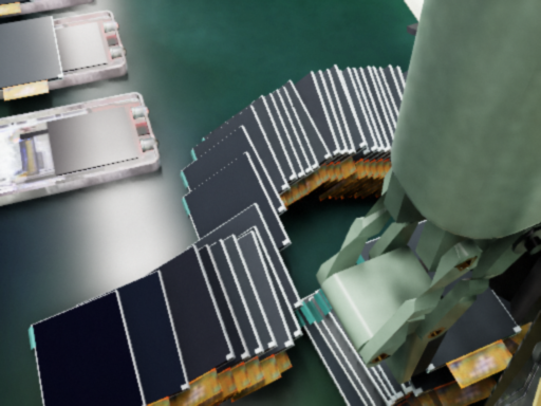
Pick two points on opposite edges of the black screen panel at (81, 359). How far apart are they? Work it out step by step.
Actual size ≈ 4.3 cm
Edges: (38, 370), (132, 347)
Apparent size = √((132 − 38)² + (370 − 347)²) = 97 px
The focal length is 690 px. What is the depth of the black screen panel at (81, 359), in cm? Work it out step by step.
Distance = focal length × actual size ÷ apparent size = 690 × 4.3 ÷ 97 = 30.6 cm
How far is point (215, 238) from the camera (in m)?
0.340
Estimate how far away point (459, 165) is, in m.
0.144
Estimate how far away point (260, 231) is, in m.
0.330
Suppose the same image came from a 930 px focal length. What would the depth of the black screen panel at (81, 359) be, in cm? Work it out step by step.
Distance = focal length × actual size ÷ apparent size = 930 × 4.3 ÷ 97 = 41.2 cm
